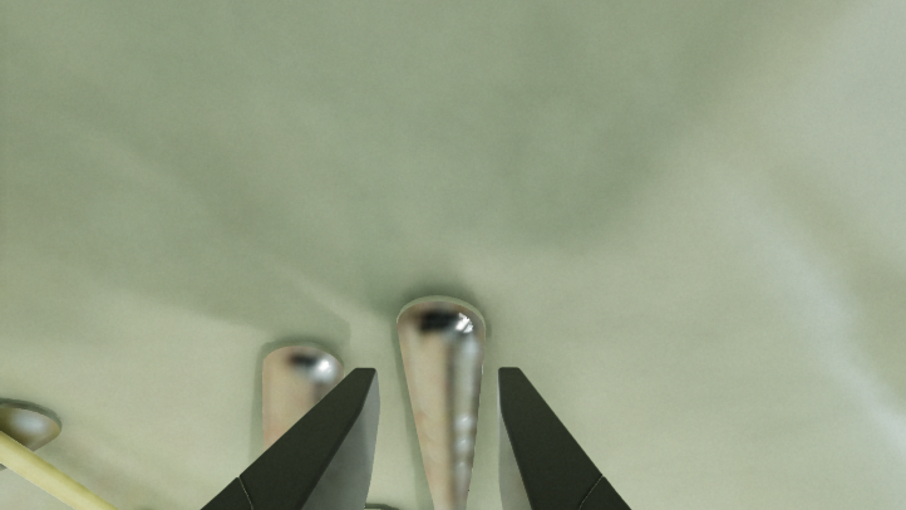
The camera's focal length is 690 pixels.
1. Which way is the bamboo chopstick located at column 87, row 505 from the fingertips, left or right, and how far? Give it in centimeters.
8.8 cm left
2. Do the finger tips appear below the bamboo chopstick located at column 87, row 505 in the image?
no
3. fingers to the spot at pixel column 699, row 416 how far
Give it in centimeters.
6.3 cm
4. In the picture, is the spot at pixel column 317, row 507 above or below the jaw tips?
below
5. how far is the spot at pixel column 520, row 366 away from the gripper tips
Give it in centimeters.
1.9 cm
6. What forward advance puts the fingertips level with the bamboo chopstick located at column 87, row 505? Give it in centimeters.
1.6 cm
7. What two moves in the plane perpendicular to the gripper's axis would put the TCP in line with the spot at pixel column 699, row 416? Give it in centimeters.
5.6 cm right, 2.5 cm down
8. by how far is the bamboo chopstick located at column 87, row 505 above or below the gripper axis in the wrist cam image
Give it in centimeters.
5.7 cm down
